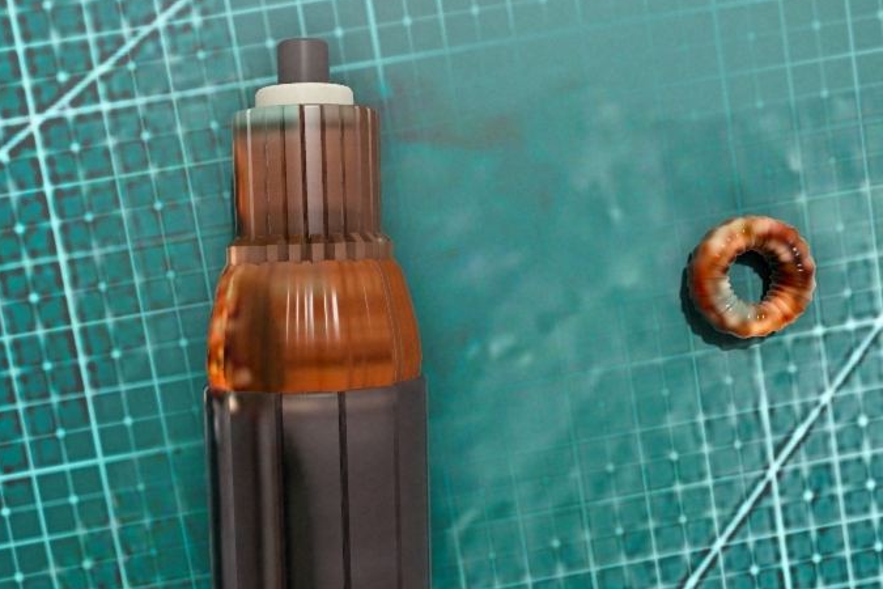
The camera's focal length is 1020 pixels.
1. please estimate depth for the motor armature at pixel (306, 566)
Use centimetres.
12.2 cm
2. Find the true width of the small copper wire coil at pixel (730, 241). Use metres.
0.018 m
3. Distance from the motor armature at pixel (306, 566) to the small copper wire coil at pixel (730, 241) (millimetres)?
75 mm
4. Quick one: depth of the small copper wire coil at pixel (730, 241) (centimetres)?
14.4 cm
